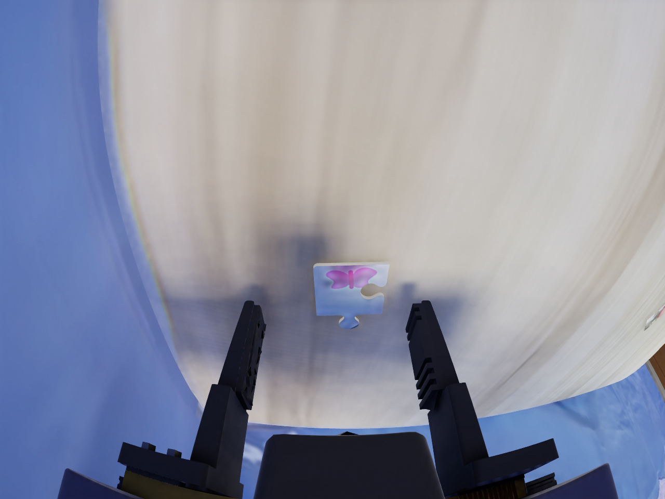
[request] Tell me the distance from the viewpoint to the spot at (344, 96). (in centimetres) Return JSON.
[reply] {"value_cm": 7.9}
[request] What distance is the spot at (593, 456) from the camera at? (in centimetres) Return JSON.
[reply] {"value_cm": 19.6}
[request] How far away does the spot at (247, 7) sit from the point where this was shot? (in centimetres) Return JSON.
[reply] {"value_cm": 6.1}
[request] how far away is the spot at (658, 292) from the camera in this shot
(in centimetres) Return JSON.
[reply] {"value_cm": 15.0}
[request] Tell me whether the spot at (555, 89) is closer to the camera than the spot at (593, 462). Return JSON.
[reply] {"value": true}
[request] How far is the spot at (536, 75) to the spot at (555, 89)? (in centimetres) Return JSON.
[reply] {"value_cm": 1.0}
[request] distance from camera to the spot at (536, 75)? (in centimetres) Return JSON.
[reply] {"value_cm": 7.1}
